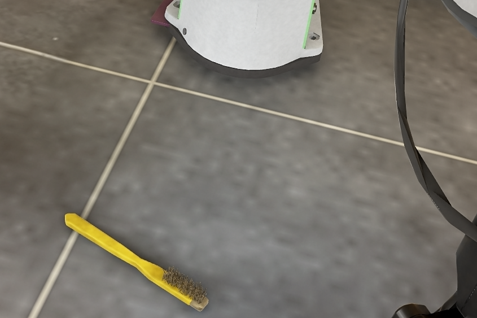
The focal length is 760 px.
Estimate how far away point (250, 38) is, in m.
0.813
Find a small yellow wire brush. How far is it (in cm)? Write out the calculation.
Pixel: (187, 290)
Opposite edges: (64, 217), (208, 301)
Span in the image = √((208 − 64)² + (301 − 217)²) = 167 px
Real span ≈ 15.0 cm
Depth = focal length × real span / span in the image = 760 × 15.0 / 167 = 68.3 cm
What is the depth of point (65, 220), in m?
0.675
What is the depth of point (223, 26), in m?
0.812
